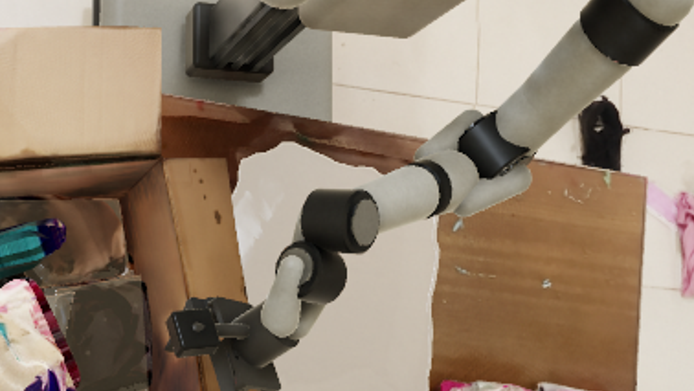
* **more distant: the surface at (509, 342) or the cream patterned folded garment at (4, 338):** The surface at (509, 342).
* **closest to lens, the surface at (480, 182) or the surface at (586, 206):** The surface at (480, 182).
* **proximity winner the surface at (608, 237) vs the surface at (472, 127):** The surface at (472, 127).
* **the surface at (362, 160) z-depth:** 1.8m.
* **the surface at (241, 364) distance from lens:** 1.1m.
* **point-to-point distance the surface at (241, 364)–the cream patterned folded garment at (4, 338):** 0.3m.
